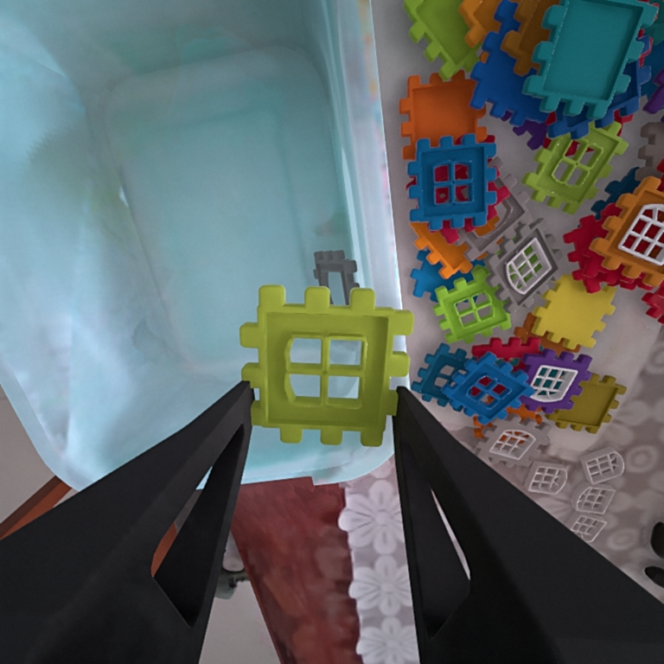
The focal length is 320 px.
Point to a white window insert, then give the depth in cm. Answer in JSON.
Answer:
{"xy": [602, 510], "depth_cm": 31.1}

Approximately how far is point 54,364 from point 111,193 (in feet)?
0.419

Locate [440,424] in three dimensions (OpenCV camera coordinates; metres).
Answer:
(0.028, 0.024, 0.083)

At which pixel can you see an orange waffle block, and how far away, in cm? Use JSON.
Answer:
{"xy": [634, 268], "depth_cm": 20.4}

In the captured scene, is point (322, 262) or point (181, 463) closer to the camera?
point (181, 463)

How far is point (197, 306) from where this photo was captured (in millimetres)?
256

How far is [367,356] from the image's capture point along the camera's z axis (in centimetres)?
10.6

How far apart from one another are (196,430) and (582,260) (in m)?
0.276

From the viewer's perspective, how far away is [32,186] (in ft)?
0.541

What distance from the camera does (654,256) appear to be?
0.691 feet

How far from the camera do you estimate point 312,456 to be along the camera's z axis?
0.548 ft

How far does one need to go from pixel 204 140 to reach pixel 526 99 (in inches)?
8.18

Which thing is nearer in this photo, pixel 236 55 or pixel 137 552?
pixel 137 552

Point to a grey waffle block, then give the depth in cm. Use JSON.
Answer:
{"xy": [515, 424], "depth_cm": 26.9}

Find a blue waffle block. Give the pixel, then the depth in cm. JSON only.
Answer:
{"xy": [511, 98], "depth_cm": 19.2}

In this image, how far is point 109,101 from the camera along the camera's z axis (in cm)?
21.3

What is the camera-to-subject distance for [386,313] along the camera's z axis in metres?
0.099

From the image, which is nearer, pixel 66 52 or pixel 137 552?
pixel 137 552

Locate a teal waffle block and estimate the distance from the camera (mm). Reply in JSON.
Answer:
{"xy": [569, 71], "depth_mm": 173}

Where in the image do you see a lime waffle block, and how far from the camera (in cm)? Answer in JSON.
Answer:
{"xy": [284, 331], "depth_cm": 10.4}

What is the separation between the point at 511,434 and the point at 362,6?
30.1 centimetres

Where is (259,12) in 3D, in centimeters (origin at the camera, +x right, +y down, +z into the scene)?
(-4.0, -17.5, 17.4)

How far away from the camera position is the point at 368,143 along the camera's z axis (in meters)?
0.112
